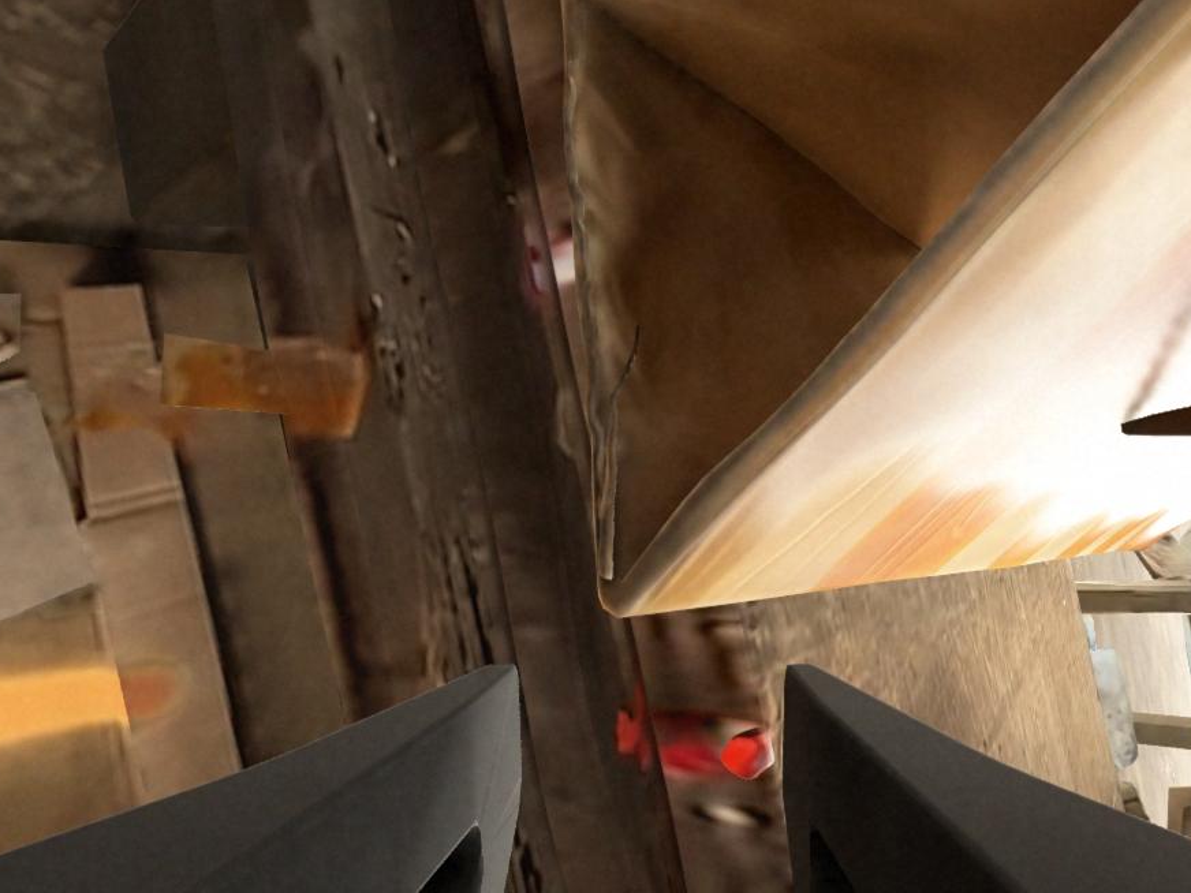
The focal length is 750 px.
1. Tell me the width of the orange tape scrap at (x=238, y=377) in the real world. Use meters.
0.020 m
